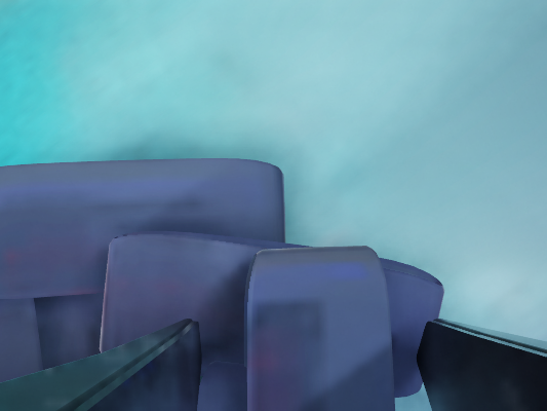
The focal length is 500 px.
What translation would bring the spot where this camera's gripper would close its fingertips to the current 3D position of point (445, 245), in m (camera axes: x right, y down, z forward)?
(0.032, -0.016, 0.020)

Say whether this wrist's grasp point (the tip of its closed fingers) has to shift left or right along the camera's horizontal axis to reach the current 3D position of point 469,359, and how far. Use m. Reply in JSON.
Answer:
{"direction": "right", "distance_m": 0.022}

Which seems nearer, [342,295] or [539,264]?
[342,295]

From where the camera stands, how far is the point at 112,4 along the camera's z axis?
0.408ft

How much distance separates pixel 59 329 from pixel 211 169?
47 mm

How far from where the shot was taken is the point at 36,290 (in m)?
0.098

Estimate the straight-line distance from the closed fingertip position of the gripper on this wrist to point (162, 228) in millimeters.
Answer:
37

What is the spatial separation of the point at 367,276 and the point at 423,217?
30 millimetres

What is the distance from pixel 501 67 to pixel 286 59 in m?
0.051

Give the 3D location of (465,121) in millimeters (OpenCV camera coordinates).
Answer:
(45, -20, 118)

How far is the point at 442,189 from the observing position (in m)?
0.117

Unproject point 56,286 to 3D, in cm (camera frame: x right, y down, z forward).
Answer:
(-4.4, 1.6, 9.9)

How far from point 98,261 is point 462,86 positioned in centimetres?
9.2

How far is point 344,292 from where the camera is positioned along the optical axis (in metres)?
0.093

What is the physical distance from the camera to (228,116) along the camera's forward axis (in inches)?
4.74

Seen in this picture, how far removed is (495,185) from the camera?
0.117 metres

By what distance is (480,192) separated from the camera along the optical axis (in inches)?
4.59

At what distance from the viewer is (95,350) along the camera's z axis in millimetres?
103

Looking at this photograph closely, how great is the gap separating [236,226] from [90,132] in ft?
0.153

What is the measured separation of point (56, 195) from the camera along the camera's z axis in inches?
3.96

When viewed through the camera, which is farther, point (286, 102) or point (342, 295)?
point (286, 102)

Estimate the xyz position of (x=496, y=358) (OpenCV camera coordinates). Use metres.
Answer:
(0.030, 0.021, 0.068)

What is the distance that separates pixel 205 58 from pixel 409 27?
0.050m

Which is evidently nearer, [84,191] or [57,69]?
[84,191]

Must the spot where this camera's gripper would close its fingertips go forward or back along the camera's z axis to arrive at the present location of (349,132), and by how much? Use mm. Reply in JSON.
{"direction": "forward", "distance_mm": 23}
